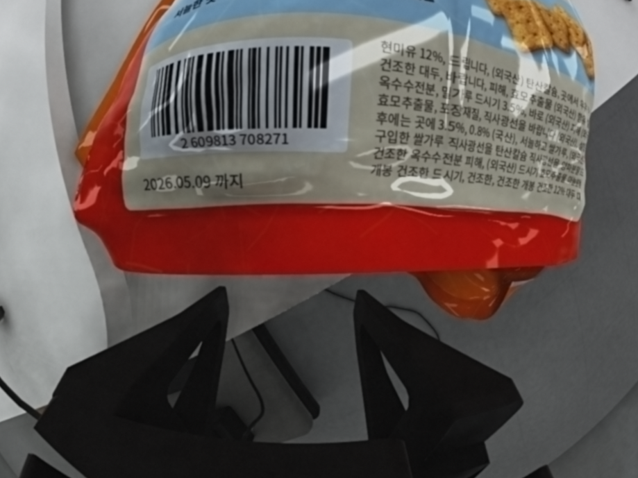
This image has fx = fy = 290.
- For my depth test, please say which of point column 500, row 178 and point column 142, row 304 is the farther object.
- point column 142, row 304
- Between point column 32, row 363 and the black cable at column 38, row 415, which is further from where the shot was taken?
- point column 32, row 363
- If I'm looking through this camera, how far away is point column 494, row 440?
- 84.1 centimetres
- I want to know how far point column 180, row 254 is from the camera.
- 6.1 centimetres
